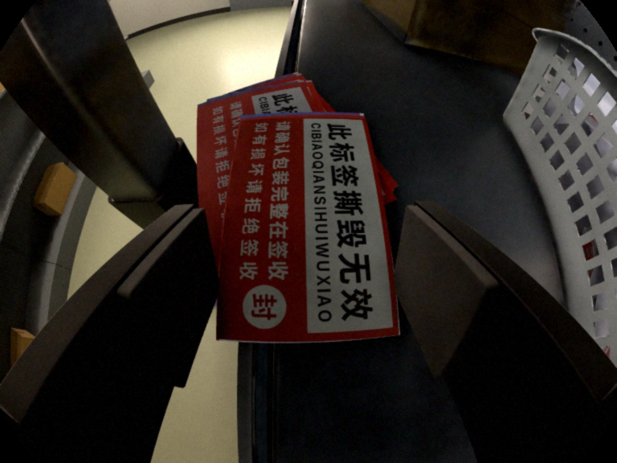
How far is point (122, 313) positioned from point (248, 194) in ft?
0.193

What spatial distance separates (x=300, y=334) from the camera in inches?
2.56

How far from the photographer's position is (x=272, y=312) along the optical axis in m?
0.067

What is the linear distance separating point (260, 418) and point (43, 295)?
1.893m

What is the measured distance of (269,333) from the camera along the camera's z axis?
0.065 metres

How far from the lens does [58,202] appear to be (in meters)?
1.040

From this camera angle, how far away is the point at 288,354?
0.072 metres

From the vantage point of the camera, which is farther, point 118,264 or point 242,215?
point 242,215

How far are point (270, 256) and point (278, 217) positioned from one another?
0.043 ft

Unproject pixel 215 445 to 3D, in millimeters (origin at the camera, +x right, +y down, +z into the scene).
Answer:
(-446, 1028, 804)

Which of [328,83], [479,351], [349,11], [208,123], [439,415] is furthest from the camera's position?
[349,11]

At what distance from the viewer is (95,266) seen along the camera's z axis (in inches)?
44.18

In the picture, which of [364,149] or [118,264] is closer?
[118,264]

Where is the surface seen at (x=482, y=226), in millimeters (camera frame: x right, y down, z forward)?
(77, -2, 90)

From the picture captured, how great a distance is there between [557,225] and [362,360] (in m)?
0.120

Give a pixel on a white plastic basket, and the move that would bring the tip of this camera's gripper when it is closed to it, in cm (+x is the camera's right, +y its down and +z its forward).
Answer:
(548, 182), offset (12.8, -3.2, 1.7)

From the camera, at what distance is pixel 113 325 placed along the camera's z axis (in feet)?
0.088

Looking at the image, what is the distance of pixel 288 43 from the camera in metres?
0.147
